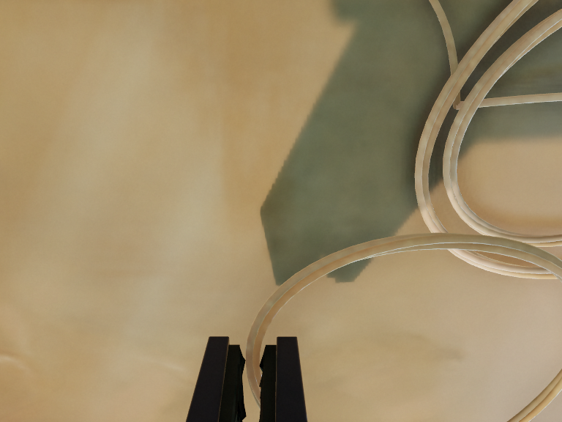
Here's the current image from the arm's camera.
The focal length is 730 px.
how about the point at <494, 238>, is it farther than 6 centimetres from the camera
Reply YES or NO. YES
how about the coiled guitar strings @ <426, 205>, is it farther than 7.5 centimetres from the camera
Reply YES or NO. YES
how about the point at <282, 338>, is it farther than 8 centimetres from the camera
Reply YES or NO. YES
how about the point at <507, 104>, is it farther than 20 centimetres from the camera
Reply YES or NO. NO
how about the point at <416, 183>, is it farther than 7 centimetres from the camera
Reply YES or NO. YES
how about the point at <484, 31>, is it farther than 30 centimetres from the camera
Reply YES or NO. NO
